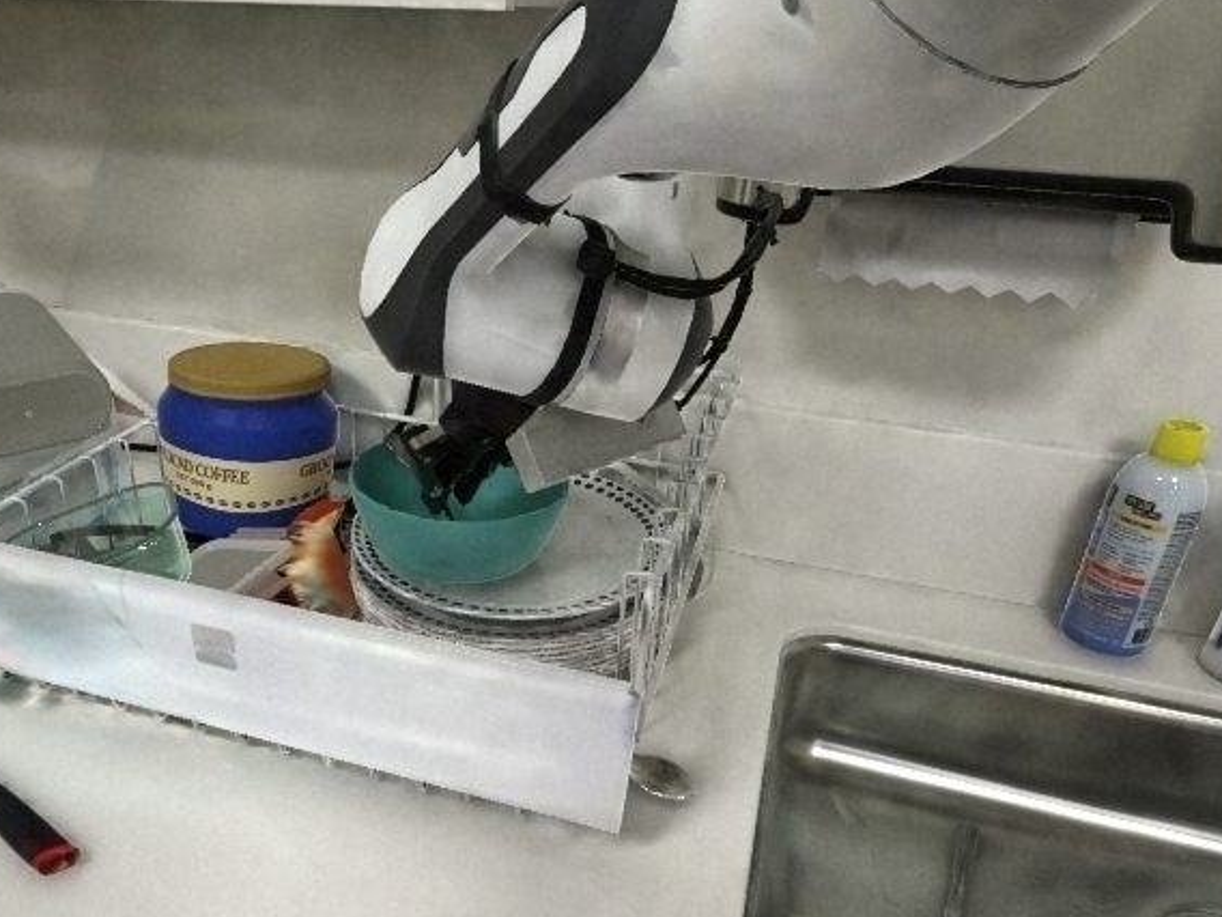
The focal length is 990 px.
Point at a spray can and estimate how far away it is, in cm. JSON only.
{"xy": [1171, 513], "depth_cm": 77.1}
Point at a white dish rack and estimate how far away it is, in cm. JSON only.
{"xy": [433, 715], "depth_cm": 61.3}
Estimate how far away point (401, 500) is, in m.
0.837
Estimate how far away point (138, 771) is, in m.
0.686
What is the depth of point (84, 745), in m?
0.708
